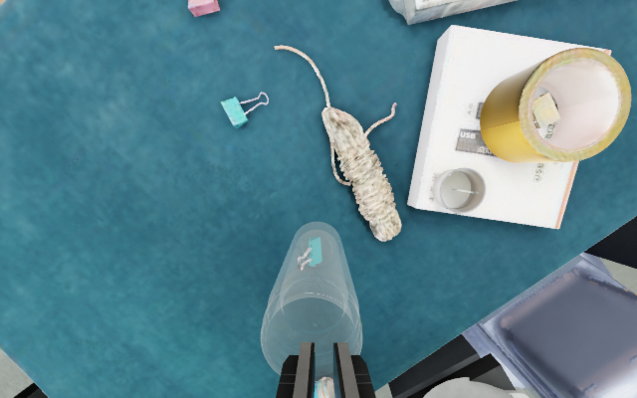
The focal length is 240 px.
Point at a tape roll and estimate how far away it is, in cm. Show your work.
Pixel: (505, 116)
Endpoints: (533, 64), (581, 159)
Span in the image = sqrt((581 - 533)^2 + (159 - 64)^2) = 106 px
Real span: about 9.9 cm
Distance = focal length * real span / span in the image = 240 * 9.9 / 106 = 22.4 cm
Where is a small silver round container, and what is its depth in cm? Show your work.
Pixel: (458, 194)
Endpoints: (458, 168), (458, 212)
Span in the image = 212 - 168 = 44 px
Real span: about 5.0 cm
Distance = focal length * real span / span in the image = 240 * 5.0 / 44 = 27.3 cm
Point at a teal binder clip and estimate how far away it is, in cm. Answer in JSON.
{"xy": [239, 116], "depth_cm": 29.9}
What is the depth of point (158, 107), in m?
0.308
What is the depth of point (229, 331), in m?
0.344
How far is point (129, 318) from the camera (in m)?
0.344
